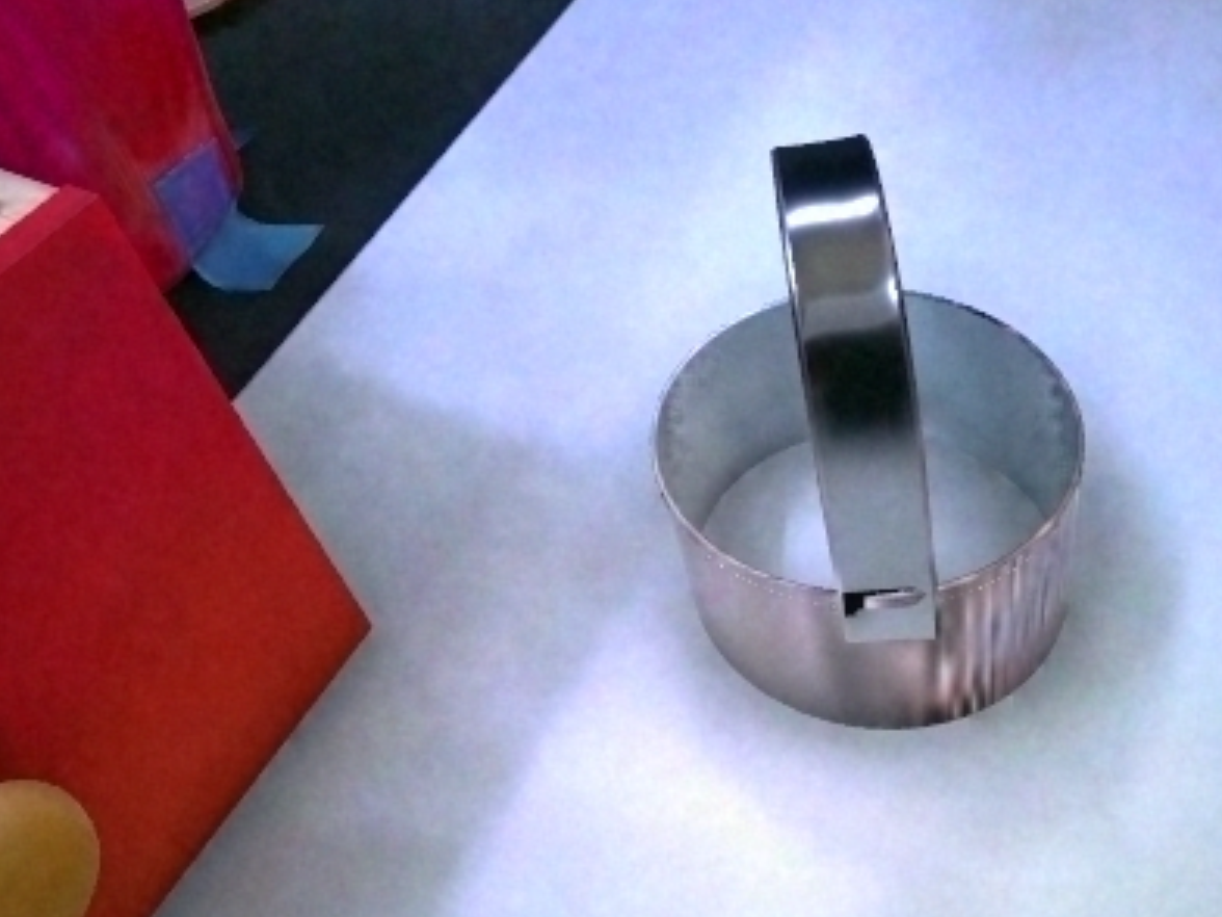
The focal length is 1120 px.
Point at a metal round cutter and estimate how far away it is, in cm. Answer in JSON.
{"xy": [886, 631], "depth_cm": 13.8}
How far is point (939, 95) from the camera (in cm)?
26.4
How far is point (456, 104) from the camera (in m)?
0.32
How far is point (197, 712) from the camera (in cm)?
15.3
